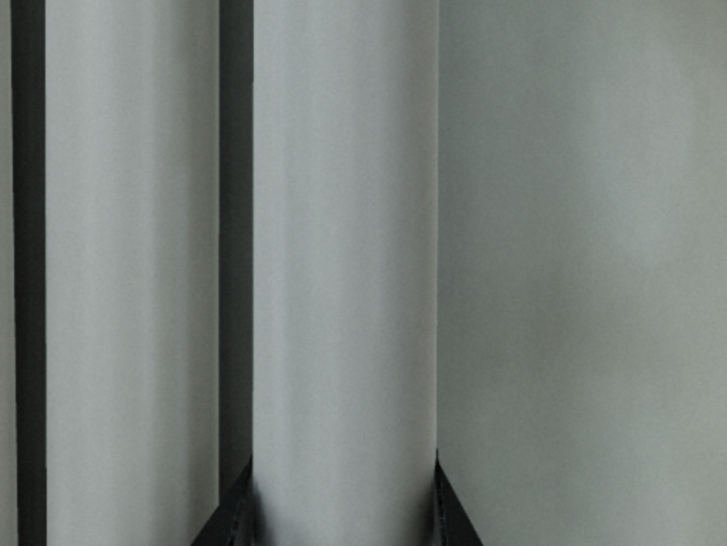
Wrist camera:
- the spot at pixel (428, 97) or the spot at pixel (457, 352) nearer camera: The spot at pixel (428, 97).
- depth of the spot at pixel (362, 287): 132 millimetres.
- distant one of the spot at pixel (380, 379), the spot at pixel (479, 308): The spot at pixel (479, 308).
